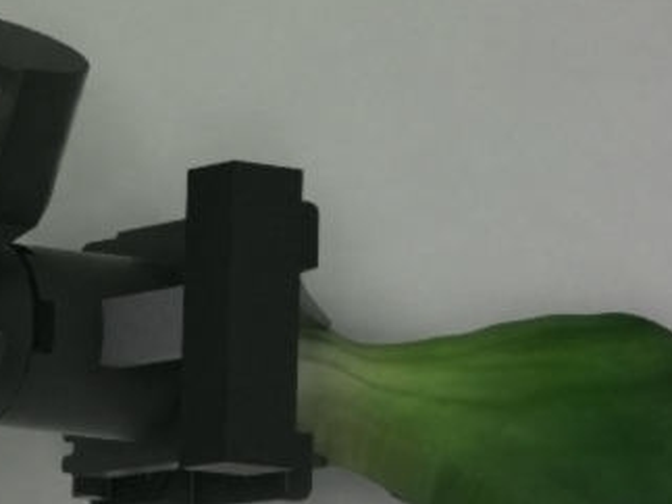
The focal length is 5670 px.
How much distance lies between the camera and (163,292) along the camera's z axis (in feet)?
5.592

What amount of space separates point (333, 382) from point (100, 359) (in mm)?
139

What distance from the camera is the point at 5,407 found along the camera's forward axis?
172.2 centimetres

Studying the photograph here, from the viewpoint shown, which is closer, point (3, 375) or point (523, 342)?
point (3, 375)

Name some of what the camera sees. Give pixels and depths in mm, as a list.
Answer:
- green leafy vegetable [550,444]: 1824 mm

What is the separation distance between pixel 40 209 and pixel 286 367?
9.0cm

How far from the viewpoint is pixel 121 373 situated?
5.691ft

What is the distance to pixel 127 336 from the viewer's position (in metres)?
1.718

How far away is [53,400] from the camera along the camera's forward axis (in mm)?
1728

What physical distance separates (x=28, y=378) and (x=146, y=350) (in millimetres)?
38

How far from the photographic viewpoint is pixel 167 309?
170.2cm

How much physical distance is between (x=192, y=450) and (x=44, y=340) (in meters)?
0.070

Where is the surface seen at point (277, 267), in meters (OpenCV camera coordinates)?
(-0.017, 0.005, 1.685)

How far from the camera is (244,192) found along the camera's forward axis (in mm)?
1681

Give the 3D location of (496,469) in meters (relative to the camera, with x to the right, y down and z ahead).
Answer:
(0.051, 0.070, 1.826)

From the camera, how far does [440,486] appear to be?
1.834 metres
